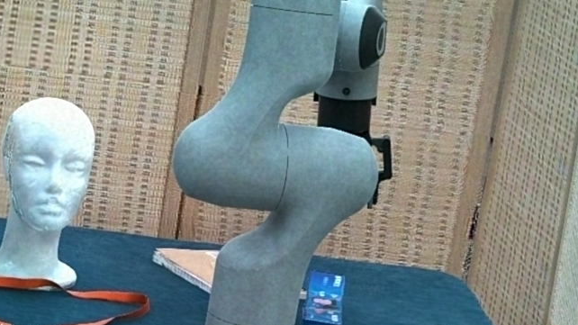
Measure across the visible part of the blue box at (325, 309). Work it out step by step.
Physical size: about 5.7 cm
Edge pixels: (302, 308), (341, 310)
Apparent size = sqrt((341 - 302)^2 + (310 - 308)^2) = 39 px
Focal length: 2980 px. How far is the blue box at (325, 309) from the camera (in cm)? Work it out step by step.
Depth = focal length * physical size / apparent size = 2980 * 5.7 / 39 = 435.5 cm
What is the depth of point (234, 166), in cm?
361.2
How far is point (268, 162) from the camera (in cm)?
362.0
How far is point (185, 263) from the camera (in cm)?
448.6
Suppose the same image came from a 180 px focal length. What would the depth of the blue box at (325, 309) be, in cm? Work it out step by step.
Depth = focal length * physical size / apparent size = 180 * 5.7 / 39 = 26.3 cm
